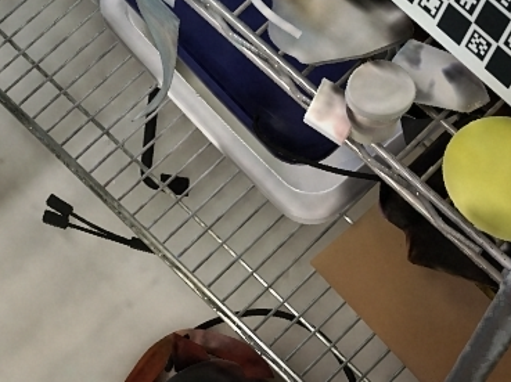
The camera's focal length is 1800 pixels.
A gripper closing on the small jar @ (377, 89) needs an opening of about 53 mm.
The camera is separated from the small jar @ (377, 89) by 1087 mm.
